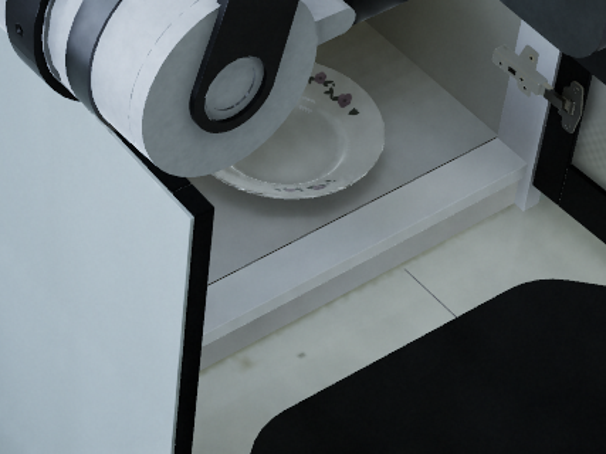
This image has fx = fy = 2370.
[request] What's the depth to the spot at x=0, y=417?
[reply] 1.74 m.
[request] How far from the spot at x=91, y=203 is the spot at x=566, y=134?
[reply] 1.00 m.
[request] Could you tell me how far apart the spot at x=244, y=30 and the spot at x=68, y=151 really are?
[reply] 0.45 m.
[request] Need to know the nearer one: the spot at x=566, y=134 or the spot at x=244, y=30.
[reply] The spot at x=244, y=30.
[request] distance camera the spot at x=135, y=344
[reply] 1.49 m.
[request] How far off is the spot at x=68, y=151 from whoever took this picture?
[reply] 1.46 m.
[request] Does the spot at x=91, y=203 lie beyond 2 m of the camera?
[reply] Nope.
